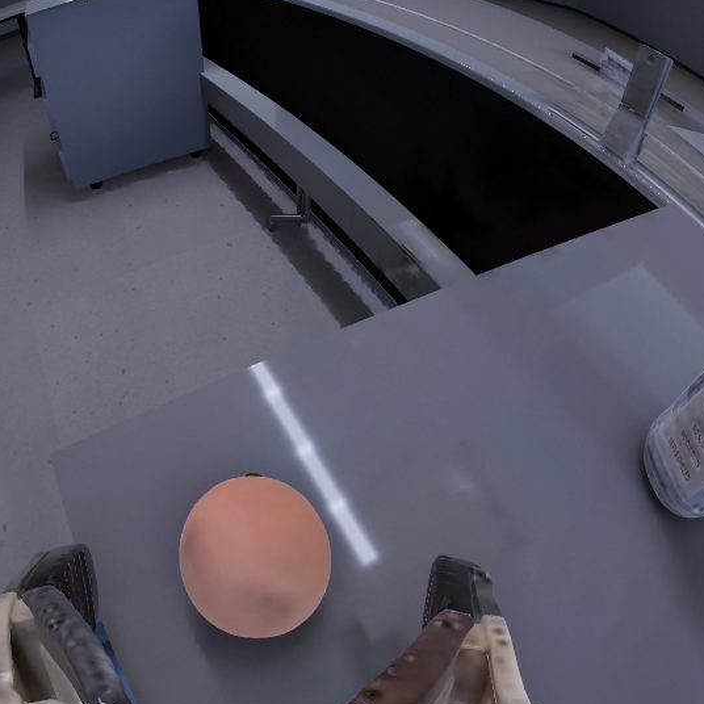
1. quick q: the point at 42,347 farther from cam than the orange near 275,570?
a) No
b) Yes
b
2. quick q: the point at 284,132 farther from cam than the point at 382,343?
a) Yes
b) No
a
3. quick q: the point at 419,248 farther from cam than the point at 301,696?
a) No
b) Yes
b
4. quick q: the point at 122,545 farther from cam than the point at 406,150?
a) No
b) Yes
a
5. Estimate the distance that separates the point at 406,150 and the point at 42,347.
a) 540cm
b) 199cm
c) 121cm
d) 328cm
c
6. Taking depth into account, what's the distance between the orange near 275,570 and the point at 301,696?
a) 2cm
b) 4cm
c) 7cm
c
